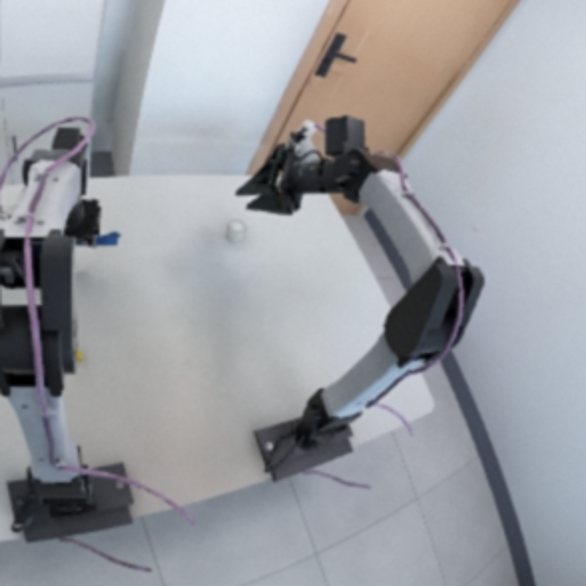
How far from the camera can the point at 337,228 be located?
3.774 ft

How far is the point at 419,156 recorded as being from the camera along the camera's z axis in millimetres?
2130

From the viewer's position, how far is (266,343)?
0.83 m

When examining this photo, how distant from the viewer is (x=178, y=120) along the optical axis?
1393 mm

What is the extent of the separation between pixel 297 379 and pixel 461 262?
471 mm

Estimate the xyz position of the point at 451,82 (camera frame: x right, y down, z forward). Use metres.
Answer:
(0.856, -1.089, 1.711)

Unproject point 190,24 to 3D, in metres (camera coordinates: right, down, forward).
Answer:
(-0.311, -0.910, 1.052)

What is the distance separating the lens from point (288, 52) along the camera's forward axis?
4.273 feet

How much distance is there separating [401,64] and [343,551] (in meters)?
2.12

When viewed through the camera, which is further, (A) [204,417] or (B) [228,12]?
(B) [228,12]

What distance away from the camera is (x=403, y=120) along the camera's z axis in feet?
6.13

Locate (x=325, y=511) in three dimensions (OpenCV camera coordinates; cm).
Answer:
(15.8, 88.8, 141.0)

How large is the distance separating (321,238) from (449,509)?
155.0 cm

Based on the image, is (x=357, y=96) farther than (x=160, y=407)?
Yes

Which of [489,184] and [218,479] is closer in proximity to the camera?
[218,479]

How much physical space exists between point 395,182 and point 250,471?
1.811 feet

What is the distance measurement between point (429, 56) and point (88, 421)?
6.303 feet

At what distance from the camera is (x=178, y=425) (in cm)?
65.1

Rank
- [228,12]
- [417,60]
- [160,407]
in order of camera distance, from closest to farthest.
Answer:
[160,407]
[228,12]
[417,60]

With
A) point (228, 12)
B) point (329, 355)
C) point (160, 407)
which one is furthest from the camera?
point (228, 12)

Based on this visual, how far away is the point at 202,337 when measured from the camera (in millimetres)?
769

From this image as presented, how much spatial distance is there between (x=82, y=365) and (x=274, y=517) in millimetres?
1053

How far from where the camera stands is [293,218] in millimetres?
1089
